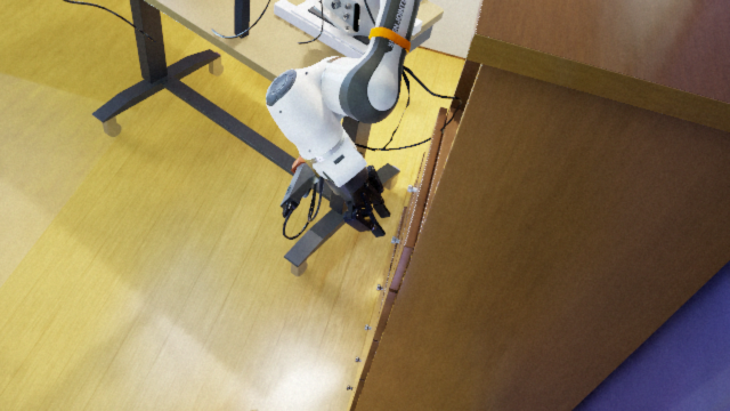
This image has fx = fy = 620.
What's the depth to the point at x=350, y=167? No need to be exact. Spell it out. one hundred two centimetres
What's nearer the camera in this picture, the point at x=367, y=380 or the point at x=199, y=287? the point at x=367, y=380
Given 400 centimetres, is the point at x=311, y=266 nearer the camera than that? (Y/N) Y
